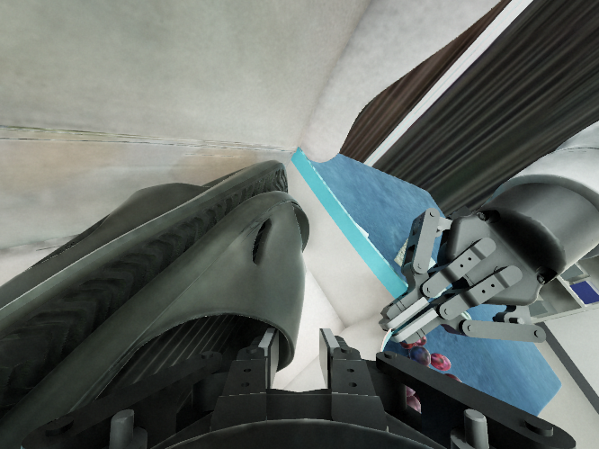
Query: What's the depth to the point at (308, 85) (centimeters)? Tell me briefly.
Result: The estimated depth of the point at (308, 85) from the camera is 21.1 cm.
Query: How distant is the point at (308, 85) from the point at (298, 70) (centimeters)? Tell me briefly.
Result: Between the point at (298, 70) and the point at (308, 85), the distance is 2.0 cm.
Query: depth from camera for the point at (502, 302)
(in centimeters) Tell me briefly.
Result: The point at (502, 302) is at a depth of 17.4 cm.
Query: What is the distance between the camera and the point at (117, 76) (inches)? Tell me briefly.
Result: Along the camera's viewing axis, the point at (117, 76) is 4.9 in out.
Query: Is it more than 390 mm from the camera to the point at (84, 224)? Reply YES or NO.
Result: NO.
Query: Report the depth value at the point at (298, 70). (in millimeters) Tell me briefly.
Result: The estimated depth of the point at (298, 70) from the camera is 193 mm.
